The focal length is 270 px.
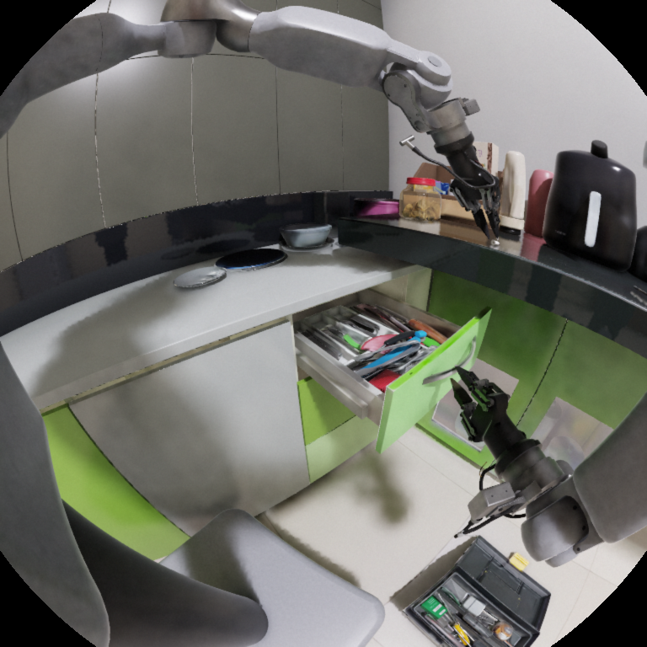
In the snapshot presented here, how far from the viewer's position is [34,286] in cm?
45.5

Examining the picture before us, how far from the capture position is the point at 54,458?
0.282 metres

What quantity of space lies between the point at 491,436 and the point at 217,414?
48.2 cm

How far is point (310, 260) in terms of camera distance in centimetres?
72.7

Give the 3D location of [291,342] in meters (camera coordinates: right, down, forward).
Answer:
(-0.066, 0.038, 0.548)

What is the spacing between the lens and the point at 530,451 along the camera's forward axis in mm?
236

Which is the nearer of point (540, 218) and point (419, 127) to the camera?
point (419, 127)

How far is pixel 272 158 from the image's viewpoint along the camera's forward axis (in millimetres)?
812

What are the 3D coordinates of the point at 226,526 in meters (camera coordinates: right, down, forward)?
(-0.237, 0.496, 0.505)

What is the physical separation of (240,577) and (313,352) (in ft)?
1.795

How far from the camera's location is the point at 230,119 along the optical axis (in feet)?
2.175

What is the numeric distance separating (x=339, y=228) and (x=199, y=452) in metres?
0.646

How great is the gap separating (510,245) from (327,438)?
2.331 ft

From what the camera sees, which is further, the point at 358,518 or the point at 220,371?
the point at 358,518

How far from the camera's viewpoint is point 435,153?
932mm

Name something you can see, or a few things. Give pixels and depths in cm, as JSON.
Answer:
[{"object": "glossy dark disc", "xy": [227, 261], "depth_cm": 75.0}, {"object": "black toolbox", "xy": [480, 564], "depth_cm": 49.3}, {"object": "cabinet door", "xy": [151, 427], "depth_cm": 41.0}, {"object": "air fryer", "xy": [595, 219], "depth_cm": 32.3}, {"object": "drawer", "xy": [357, 430], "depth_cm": 88.4}]

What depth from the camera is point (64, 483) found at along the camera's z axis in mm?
300

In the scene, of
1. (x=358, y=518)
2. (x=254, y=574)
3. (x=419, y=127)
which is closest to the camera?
(x=419, y=127)
